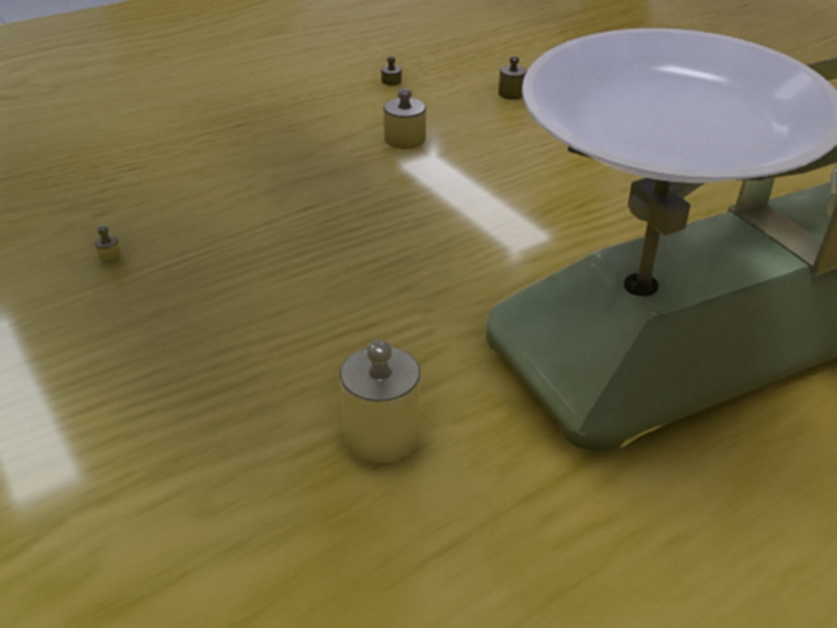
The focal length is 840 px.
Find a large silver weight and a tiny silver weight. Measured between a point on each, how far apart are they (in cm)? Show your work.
Large silver weight: pixel (373, 378), depth ≈ 23.9 cm
Tiny silver weight: pixel (105, 247), depth ≈ 32.3 cm
Difference across the image ≈ 11.6 cm
Depth difference = 32.3 - 23.9 = 8.4 cm
Distance = √(difference across the image² + depth difference²) = √(11.6² + 8.4²) = 14.3 cm
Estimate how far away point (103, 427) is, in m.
0.261
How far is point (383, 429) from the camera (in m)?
0.240
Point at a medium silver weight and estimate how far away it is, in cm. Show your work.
Pixel: (403, 110)
Opposite edges: (404, 88), (404, 148)
Size in pixels = 148 - 88 = 60 px
True size ≈ 2.8 cm
Distance from the camera = focal length × true size / size in pixels = 840 × 2.8 / 60 = 39.2 cm
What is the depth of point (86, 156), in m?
0.394
